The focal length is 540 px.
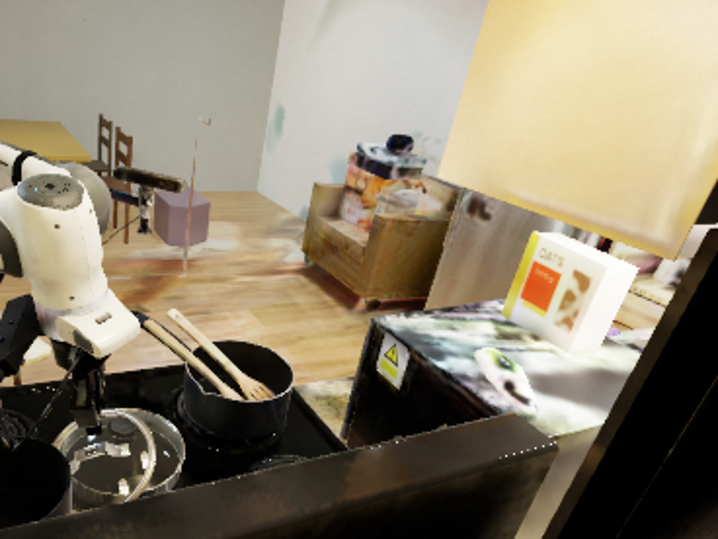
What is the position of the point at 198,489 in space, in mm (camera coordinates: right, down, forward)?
(-148, 199, 456)

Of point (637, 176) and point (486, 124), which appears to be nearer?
point (637, 176)

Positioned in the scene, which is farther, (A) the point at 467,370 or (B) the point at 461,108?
(A) the point at 467,370

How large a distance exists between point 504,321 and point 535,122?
51.5 centimetres

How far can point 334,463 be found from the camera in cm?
54.2

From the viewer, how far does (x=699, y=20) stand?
585 millimetres

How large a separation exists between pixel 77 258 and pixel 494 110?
531 millimetres

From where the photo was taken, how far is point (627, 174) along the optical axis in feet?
2.073

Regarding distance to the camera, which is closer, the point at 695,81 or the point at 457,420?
the point at 695,81

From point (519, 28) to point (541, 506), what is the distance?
0.651m

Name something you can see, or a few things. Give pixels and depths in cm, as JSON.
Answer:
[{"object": "wooden utensil", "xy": [252, 391], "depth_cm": 100.4}]

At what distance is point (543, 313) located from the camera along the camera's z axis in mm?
1094

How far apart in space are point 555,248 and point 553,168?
0.409m

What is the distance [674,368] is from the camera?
675mm

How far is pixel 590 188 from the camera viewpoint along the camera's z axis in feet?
2.162

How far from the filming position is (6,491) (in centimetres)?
65.8

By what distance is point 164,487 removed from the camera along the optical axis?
0.768 metres

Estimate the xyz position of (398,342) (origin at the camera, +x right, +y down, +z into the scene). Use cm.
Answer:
(4.9, 12.6, 96.3)
